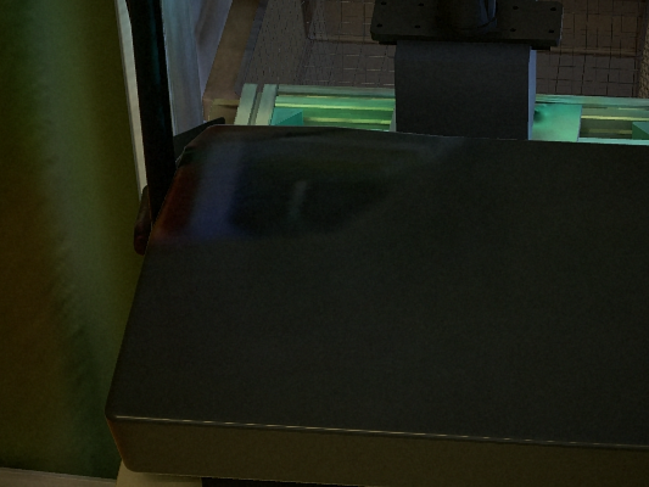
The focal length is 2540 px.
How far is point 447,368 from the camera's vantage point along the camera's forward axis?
231.2 centimetres

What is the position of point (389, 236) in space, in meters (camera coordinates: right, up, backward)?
(0.062, 0.006, -2.455)

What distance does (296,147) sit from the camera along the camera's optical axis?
256.4 cm

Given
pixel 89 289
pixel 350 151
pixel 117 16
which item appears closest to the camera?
pixel 350 151

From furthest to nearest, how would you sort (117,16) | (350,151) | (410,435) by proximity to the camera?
(117,16)
(350,151)
(410,435)

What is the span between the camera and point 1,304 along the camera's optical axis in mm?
3319

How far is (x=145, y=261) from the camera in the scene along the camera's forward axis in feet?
8.01

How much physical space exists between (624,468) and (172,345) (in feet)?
1.41

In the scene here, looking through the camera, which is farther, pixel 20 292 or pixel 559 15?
pixel 20 292

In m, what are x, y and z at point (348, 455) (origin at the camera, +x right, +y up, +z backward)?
(0.022, -0.193, -2.305)

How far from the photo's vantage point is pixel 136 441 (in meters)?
2.32

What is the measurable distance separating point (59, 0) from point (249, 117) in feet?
1.01

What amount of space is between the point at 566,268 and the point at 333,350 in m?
0.25

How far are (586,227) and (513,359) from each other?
0.20 m

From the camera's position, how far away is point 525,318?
2.36m

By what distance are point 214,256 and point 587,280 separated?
0.36m

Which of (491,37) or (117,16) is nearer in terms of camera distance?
(491,37)

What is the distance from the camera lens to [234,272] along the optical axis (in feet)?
7.95

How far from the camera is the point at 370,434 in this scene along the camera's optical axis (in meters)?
2.26

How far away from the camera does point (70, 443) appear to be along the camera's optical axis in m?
3.47

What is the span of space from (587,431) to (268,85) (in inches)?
30.34

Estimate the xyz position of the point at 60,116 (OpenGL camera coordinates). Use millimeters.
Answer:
(-321, 155, -3089)

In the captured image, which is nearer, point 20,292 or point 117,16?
point 117,16
